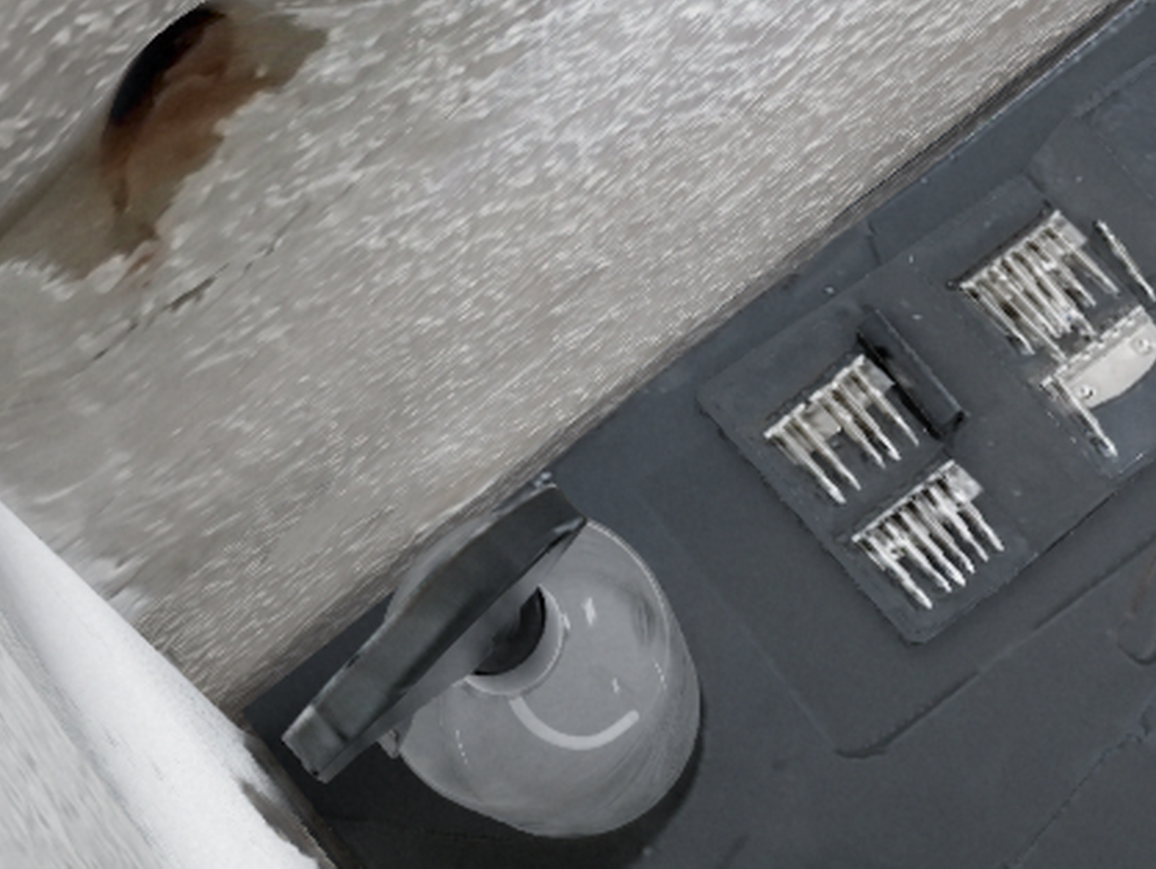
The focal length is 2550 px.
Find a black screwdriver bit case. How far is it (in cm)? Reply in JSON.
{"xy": [991, 458], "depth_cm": 80.2}
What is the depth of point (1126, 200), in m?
0.83
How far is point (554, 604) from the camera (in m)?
0.66
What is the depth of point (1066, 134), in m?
0.83
